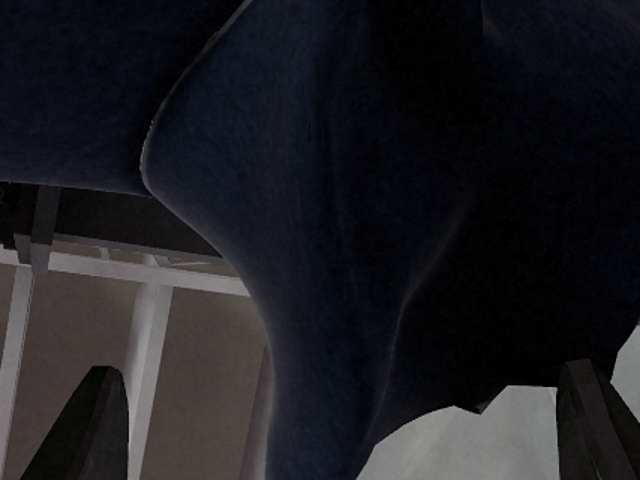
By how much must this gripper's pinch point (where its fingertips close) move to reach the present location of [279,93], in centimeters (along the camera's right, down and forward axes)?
(-1.2, -5.9, 1.2)

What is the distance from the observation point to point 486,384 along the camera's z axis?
0.671 ft

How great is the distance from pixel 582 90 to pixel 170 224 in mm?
425

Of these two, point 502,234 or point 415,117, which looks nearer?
point 415,117

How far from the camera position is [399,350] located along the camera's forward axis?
6.78 inches

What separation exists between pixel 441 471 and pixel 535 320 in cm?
181.7

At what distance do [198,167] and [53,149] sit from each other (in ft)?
0.129

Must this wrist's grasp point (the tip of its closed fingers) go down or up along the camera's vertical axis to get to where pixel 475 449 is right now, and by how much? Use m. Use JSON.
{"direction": "down", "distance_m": 0.438}

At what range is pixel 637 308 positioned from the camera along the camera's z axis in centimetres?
21.9

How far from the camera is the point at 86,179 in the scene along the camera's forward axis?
223 millimetres

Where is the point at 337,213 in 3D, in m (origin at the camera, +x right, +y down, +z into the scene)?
(0.003, -0.005, 0.142)

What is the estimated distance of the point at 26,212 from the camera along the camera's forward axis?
47.0 cm

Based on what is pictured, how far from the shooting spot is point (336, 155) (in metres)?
0.144

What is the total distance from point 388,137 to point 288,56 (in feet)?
0.088

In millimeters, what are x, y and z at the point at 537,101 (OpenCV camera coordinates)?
(49, -31, 181)

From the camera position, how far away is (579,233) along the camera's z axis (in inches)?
7.83

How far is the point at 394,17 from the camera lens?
6.67 inches

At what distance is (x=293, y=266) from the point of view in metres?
0.148

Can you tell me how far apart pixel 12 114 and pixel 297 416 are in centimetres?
9.1

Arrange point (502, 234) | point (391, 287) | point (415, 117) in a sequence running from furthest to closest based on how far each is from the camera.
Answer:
point (502, 234)
point (415, 117)
point (391, 287)

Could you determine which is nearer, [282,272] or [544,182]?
[282,272]

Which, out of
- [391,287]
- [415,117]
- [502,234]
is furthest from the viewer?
[502,234]

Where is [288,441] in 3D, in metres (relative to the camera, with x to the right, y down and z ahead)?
(-0.007, 0.047, 0.185)

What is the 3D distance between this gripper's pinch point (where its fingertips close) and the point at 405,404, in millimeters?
47

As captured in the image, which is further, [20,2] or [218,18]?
[218,18]

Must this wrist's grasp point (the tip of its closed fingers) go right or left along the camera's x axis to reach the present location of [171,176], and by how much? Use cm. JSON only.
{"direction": "left", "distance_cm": 4.2}

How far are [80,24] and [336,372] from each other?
8.8 cm
